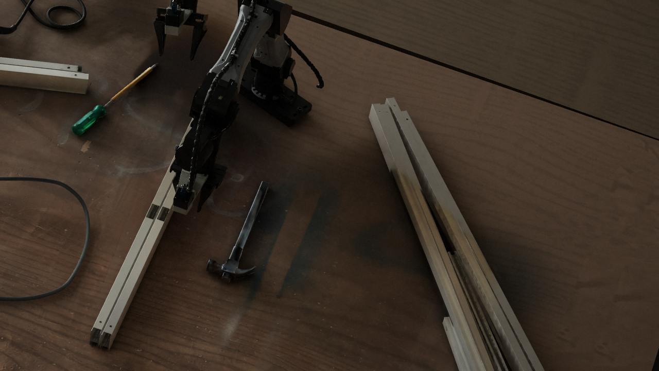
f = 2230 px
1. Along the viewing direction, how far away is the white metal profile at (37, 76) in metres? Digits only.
4.64
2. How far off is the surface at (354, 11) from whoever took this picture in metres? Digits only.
5.01
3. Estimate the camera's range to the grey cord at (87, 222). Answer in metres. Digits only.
4.42
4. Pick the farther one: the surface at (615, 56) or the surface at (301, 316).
surface at (615, 56)
